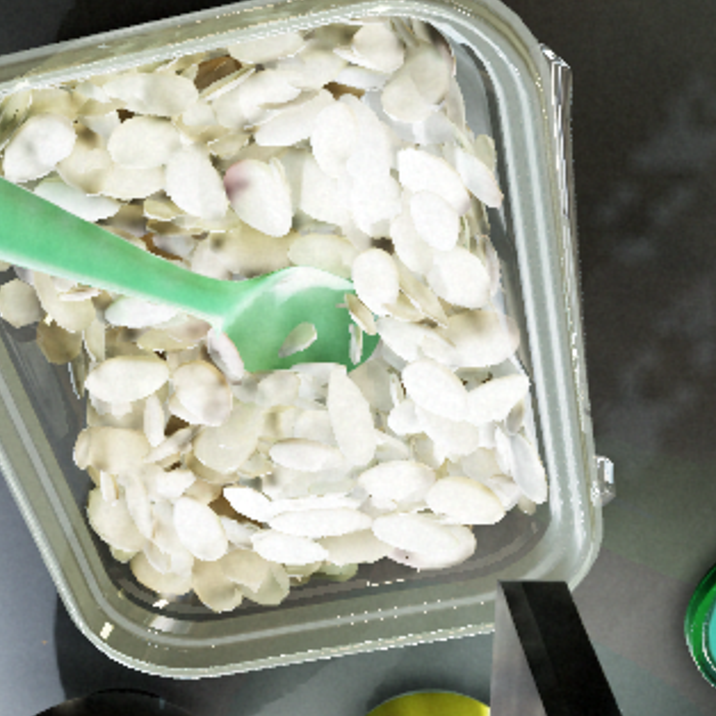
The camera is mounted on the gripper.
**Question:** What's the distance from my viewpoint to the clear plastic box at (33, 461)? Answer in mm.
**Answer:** 318 millimeters

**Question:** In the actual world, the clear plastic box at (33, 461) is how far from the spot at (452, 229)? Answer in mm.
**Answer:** 118 millimeters

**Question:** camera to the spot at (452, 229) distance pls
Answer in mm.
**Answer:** 306 millimeters

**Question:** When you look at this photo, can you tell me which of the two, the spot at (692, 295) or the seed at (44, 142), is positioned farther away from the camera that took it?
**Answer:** the spot at (692, 295)

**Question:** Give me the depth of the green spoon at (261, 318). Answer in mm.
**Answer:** 328 millimeters

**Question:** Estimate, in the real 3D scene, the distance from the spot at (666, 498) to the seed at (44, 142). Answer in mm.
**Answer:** 234 millimeters

